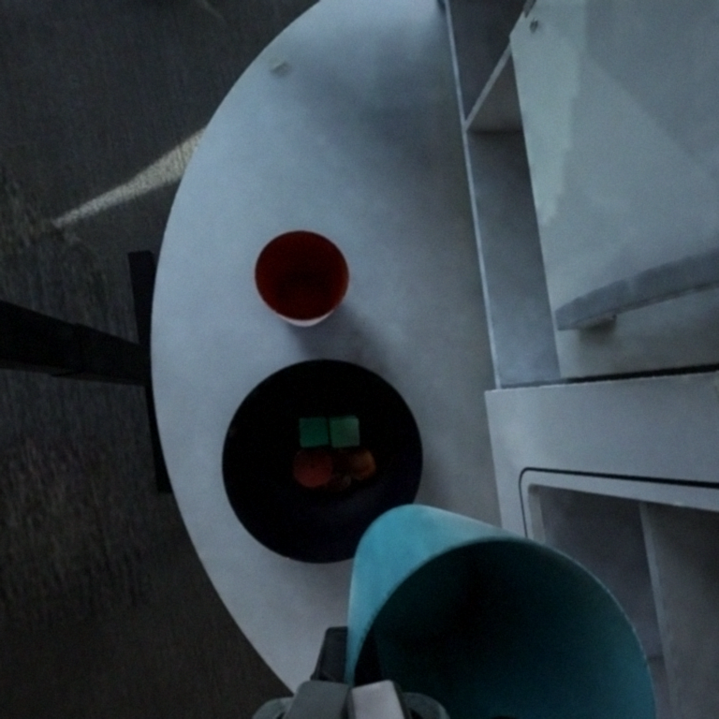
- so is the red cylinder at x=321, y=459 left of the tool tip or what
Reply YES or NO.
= YES.
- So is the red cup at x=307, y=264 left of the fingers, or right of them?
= left
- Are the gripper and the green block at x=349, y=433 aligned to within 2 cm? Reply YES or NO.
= NO.
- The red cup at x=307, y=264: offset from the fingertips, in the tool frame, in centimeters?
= left: 4.9 / up: 20.5 / forward: 27.0
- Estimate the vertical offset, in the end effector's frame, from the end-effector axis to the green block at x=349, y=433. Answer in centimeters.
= up: 4.1
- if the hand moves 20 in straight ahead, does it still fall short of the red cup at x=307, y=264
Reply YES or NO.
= NO.
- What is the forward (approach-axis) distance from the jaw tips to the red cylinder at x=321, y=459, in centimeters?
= 27.8
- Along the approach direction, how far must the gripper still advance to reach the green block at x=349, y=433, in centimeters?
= 26.8
